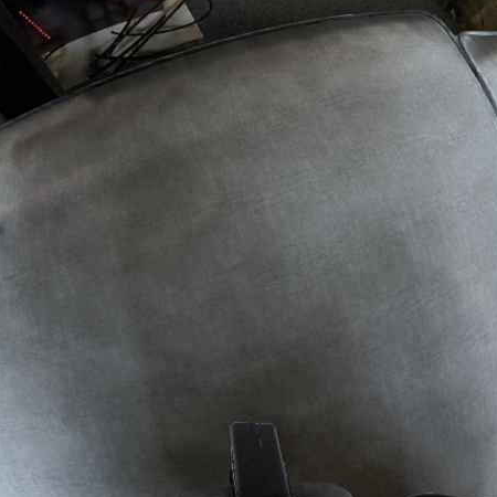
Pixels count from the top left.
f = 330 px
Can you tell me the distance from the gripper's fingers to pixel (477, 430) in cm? Around 18.6 centimetres, I'd say.
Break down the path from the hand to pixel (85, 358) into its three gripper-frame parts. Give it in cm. Shift 8.2 centimetres to the left, 0.2 centimetres up and 7.5 centimetres forward.
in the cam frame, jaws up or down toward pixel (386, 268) The answer is up.
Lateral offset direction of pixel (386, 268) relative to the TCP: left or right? Right.
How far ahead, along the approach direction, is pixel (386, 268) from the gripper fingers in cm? Roughly 7.5 centimetres.
